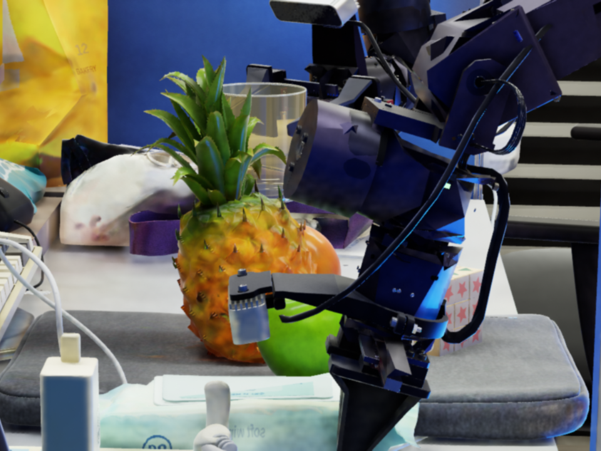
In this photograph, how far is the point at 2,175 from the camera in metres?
2.154

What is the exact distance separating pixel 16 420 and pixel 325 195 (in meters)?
0.335

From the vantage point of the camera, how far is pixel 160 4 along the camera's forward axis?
243.3cm

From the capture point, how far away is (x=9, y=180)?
2155 millimetres

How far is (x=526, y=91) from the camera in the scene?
4.315 feet

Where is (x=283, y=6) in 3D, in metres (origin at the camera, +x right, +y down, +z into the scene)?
(-0.014, -0.180, 1.853)

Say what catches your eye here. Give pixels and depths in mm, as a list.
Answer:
- white power plug (220,440): 1294 mm
- small plug (217,406): 1375 mm
- charger plug (59,377): 1292 mm

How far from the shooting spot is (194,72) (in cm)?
244.5

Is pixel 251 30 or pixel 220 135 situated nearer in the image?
pixel 220 135

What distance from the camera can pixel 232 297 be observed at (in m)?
1.329

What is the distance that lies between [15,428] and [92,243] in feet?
1.991

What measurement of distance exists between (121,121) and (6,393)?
951mm

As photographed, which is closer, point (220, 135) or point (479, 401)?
point (479, 401)

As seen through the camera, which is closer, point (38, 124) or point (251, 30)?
point (38, 124)

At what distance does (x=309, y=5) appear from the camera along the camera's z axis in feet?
6.005

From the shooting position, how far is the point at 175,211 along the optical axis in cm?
212.0

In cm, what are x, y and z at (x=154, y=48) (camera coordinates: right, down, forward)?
(-15.9, -19.2, 244.2)

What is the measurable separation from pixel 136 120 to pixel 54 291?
114.6cm
